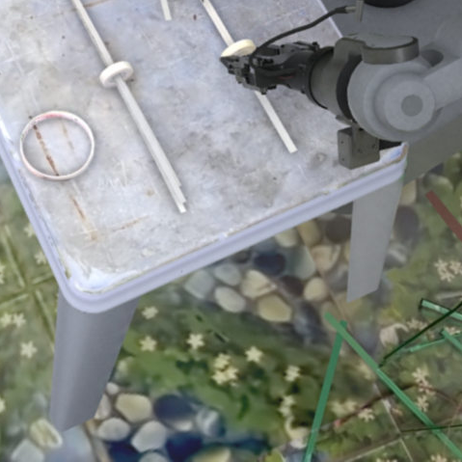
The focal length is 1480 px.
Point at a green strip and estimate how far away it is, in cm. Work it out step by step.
Pixel: (391, 384)
Opposite edges: (325, 313), (432, 427)
Apparent size = √((432 − 325)² + (427 − 313)²) = 156 px
Real size ≈ 21.7 cm
Depth = focal length × real size / apparent size = 1480 × 21.7 / 156 = 205.9 cm
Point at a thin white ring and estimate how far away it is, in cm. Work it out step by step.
Pixel: (66, 176)
Opposite edges: (20, 146), (94, 146)
Apparent size = 94 − 20 = 74 px
Real size ≈ 9.0 cm
Depth = focal length × real size / apparent size = 1480 × 9.0 / 74 = 180.0 cm
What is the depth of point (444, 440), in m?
2.092
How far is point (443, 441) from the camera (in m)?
2.092
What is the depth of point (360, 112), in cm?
151.4
